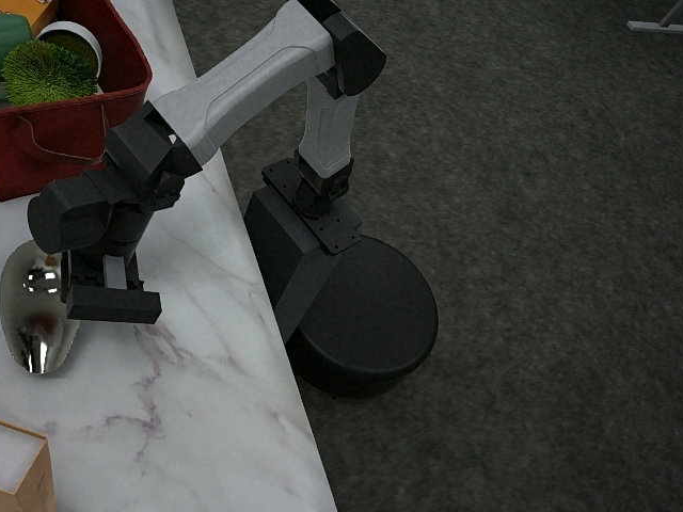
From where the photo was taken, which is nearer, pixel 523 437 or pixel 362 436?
pixel 362 436

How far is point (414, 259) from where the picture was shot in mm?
2021

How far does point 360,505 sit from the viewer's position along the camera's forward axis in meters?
1.506

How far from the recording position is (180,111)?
1.877ft

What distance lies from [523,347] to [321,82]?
150.2 centimetres

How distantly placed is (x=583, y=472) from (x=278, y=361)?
1333 millimetres

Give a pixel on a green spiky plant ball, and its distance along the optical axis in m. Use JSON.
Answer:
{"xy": [42, 78], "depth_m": 0.757}

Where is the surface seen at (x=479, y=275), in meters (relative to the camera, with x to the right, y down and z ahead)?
(0.480, 0.069, 2.085)

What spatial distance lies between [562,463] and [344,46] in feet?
5.209

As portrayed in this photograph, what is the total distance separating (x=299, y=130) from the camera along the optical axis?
7.127ft

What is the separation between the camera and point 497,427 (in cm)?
177.3

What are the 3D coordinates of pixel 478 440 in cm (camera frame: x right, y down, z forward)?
(39.4, 53.0, 172.6)

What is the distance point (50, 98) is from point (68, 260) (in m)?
0.238

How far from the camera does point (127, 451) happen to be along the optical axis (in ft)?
2.333

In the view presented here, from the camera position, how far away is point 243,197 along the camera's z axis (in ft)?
6.279

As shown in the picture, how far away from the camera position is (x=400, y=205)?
2.141 m

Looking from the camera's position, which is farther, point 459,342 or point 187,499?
point 459,342

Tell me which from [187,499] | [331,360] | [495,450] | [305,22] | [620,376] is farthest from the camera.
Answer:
[620,376]
